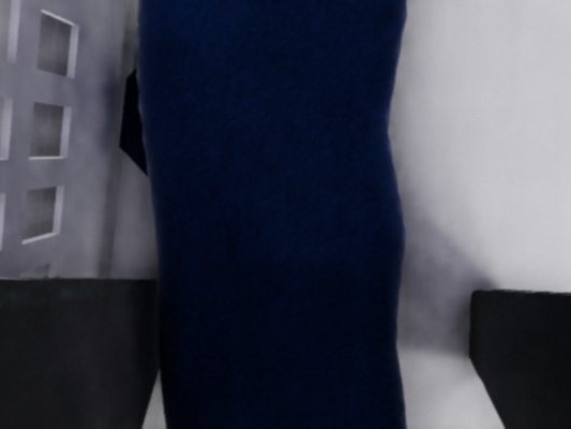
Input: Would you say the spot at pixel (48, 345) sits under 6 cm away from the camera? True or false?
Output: True
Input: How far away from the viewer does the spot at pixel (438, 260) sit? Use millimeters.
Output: Approximately 93 mm
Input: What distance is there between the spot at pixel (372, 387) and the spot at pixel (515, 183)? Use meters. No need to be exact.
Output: Approximately 0.05 m
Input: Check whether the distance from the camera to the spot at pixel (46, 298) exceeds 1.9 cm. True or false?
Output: True
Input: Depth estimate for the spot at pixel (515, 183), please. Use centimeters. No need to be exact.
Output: Approximately 9 cm
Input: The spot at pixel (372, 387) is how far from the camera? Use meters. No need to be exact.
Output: Approximately 0.07 m
